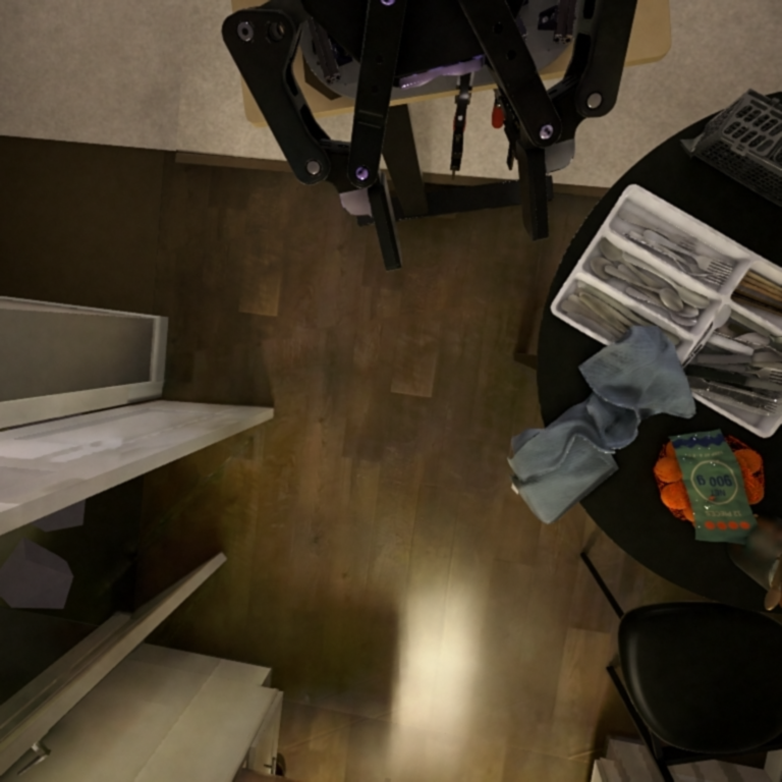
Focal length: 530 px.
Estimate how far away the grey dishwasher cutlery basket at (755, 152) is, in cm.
95.6
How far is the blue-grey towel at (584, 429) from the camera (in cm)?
112.1
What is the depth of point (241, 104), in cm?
187.4
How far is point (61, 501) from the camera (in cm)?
91.3
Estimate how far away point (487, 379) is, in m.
1.868
